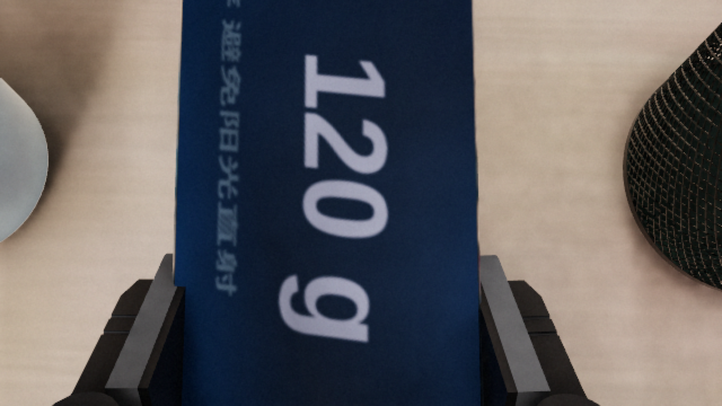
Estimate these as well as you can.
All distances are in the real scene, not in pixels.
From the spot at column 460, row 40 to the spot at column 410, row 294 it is 5 centimeters.
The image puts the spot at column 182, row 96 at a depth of 12 centimeters.
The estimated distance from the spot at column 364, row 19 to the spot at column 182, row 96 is 4 centimeters.
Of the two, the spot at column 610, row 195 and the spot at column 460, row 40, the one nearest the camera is the spot at column 460, row 40.
